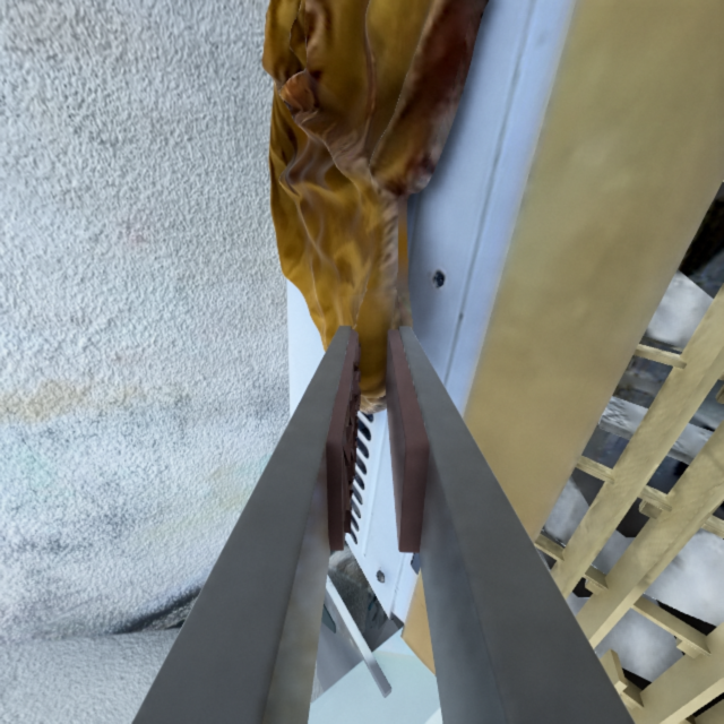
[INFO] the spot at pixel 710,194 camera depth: 5.7 centimetres
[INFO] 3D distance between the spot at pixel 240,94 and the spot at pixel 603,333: 99.8 centimetres
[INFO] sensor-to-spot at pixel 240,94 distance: 77.3 centimetres
